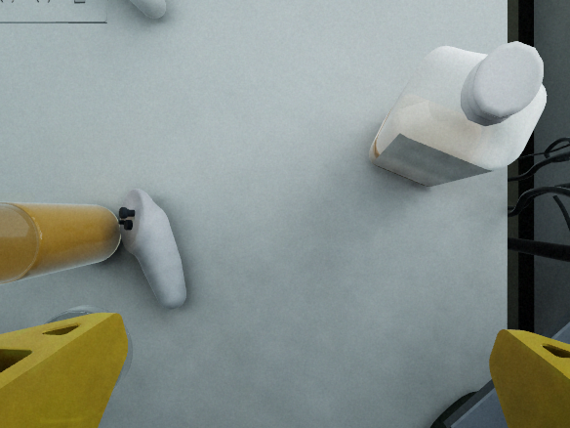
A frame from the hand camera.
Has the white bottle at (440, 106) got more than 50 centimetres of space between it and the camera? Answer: No.
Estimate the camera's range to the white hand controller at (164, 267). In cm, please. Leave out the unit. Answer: 37.9
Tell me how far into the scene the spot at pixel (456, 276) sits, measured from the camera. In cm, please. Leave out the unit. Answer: 39.1
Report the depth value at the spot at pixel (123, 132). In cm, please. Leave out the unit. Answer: 42.1
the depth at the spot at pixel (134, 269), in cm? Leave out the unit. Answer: 42.1
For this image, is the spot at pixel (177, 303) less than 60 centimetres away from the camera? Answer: Yes.
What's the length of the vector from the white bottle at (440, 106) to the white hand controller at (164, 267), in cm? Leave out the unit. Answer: 29.8
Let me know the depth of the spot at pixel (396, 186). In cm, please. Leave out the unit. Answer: 39.5
